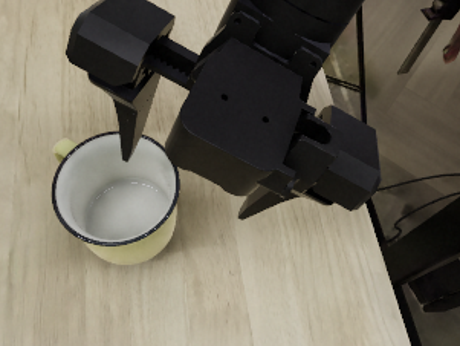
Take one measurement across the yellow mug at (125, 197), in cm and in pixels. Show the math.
Actual span: about 9.4 cm
Edges: (51, 197), (178, 197)
Span in pixels = 178 - 51 = 127 px
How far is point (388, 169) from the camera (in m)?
1.266
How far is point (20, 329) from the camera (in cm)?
35.5
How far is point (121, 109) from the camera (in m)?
0.258
